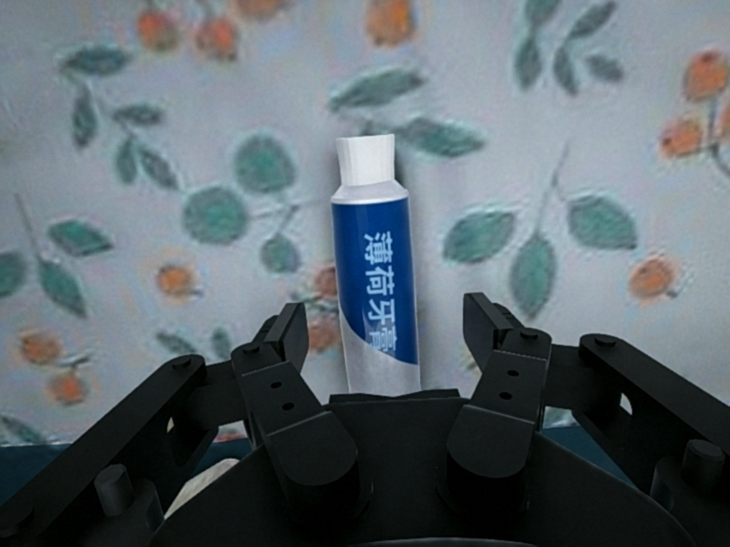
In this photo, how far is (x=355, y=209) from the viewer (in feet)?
0.515

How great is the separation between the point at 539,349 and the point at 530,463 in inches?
1.62

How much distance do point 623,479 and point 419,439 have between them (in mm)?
260

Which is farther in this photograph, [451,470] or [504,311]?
[504,311]

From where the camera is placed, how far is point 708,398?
3.00 inches

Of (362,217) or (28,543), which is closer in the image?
(28,543)

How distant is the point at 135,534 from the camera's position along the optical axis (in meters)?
0.063

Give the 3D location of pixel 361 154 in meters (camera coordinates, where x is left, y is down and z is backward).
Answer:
(0.001, -0.050, -0.154)

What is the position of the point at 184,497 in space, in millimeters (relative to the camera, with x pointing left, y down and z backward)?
(103, 128, -209)

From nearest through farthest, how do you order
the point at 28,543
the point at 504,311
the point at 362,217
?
1. the point at 28,543
2. the point at 504,311
3. the point at 362,217

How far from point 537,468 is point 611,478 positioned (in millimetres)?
12

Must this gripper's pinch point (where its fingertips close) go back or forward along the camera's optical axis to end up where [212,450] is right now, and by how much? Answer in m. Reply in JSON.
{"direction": "forward", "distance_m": 0.087}

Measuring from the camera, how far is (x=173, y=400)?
0.090m

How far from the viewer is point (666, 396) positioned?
0.078m

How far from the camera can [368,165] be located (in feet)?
0.510

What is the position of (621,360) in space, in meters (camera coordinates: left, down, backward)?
(-0.064, 0.022, -0.092)

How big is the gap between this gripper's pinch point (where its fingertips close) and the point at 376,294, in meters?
0.019

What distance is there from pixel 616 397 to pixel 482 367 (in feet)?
0.132

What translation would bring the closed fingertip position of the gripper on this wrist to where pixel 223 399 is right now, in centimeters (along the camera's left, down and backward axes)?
(4.9, 1.7, 4.9)

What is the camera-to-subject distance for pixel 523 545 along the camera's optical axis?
1.08 inches

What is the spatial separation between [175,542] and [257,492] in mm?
13

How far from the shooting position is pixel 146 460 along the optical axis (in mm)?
80

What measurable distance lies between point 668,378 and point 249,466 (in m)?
0.093

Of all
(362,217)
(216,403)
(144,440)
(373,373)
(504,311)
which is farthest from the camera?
(373,373)

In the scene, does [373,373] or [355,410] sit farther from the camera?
[373,373]

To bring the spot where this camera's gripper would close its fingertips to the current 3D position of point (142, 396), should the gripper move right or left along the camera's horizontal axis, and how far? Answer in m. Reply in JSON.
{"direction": "left", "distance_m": 0.063}

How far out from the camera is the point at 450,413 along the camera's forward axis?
78mm
